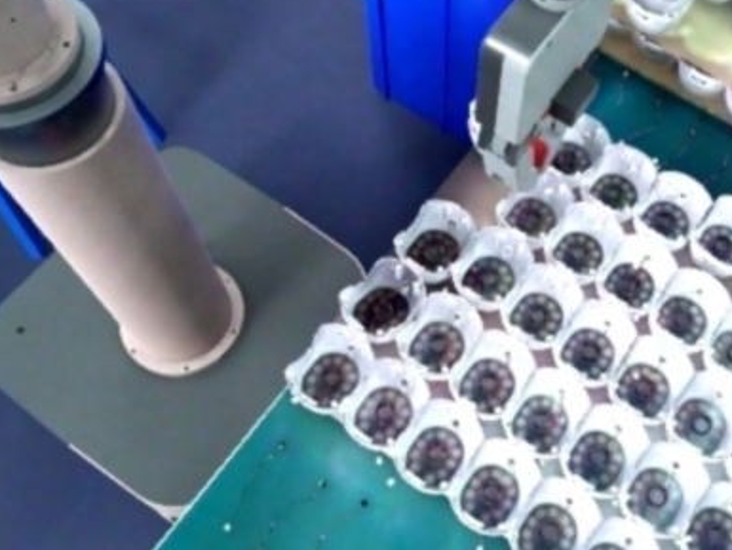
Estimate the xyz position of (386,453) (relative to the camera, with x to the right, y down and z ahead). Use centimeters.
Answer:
(2.3, 16.3, 86.8)

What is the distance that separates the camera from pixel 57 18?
0.878m

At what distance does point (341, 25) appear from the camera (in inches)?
80.47

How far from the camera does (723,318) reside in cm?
86.2

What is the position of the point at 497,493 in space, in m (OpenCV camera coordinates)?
(0.122, 0.197, 0.841)

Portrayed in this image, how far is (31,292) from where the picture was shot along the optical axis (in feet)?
5.110

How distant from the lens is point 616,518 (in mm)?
791

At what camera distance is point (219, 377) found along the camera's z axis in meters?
1.478

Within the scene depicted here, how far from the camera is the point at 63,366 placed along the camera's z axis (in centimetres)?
150.3

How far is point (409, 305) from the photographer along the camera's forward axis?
0.919 m

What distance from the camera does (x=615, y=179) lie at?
3.157 ft

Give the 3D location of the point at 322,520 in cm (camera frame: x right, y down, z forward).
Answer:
(-3.4, 21.7, 85.0)

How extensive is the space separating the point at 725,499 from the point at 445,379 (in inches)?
10.94
